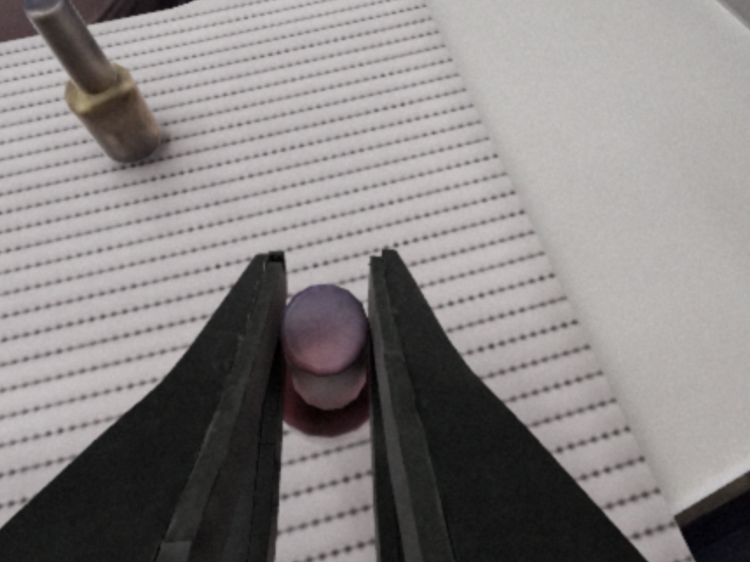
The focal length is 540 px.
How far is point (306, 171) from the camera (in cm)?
23.0
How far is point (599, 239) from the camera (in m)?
0.216
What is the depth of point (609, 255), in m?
0.213
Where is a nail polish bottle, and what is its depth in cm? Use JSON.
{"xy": [124, 143], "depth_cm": 22.1}
